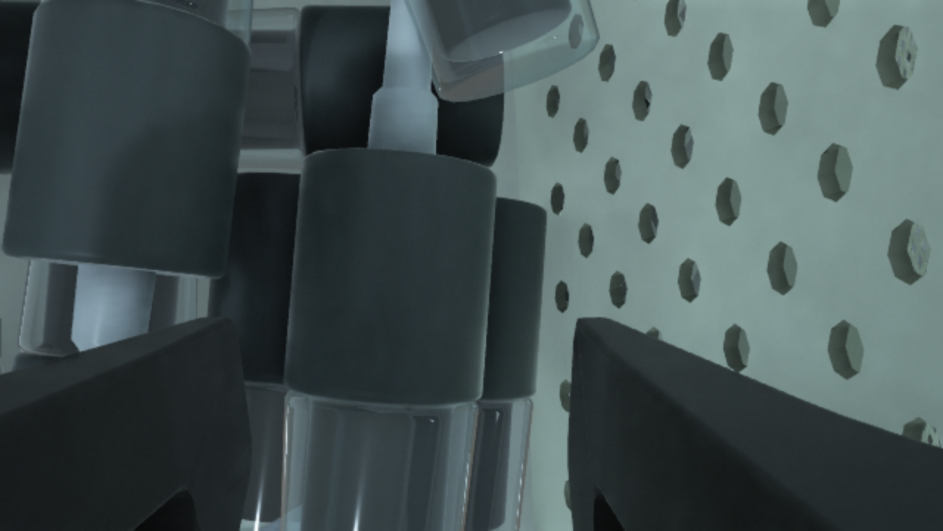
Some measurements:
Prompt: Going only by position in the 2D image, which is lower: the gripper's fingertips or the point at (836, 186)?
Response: the gripper's fingertips

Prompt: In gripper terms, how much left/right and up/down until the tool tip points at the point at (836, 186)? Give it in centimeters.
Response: 3.5 centimetres right, 1.5 centimetres up

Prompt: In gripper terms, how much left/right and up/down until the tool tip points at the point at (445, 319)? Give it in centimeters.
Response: 0.3 centimetres right, 0.1 centimetres up

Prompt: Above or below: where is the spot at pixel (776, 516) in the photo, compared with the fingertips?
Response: below

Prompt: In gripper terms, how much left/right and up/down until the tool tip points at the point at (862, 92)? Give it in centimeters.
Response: 3.6 centimetres right, 2.4 centimetres up

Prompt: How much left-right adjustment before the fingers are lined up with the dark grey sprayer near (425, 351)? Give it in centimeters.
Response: 0.1 centimetres right

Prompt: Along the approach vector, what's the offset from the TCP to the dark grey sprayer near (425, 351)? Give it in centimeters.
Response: 0.7 centimetres

